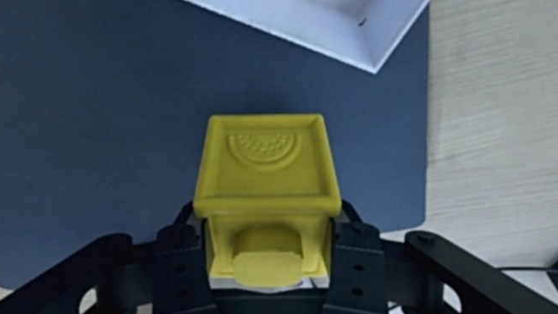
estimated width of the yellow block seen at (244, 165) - 5.1 cm.
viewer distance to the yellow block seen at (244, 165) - 13.6 cm.
